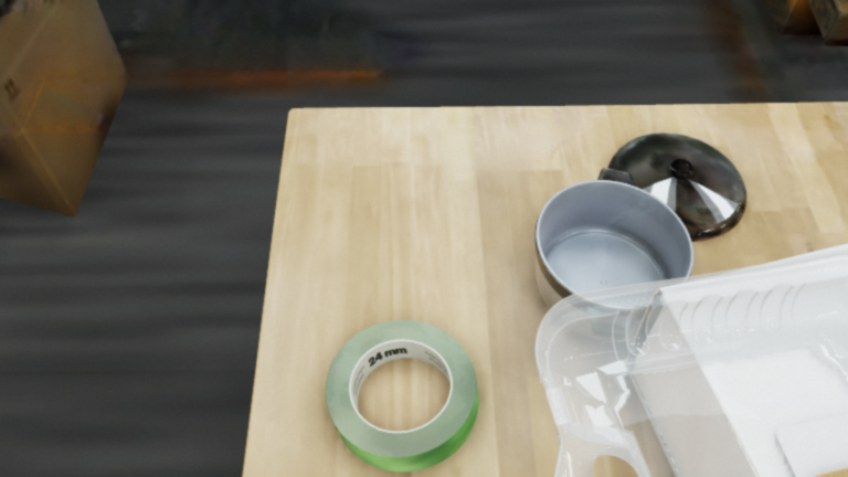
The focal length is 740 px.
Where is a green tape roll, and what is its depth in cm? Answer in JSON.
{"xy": [383, 453], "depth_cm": 51.1}
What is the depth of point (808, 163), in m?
0.69
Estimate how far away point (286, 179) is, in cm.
69.1
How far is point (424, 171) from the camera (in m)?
0.69
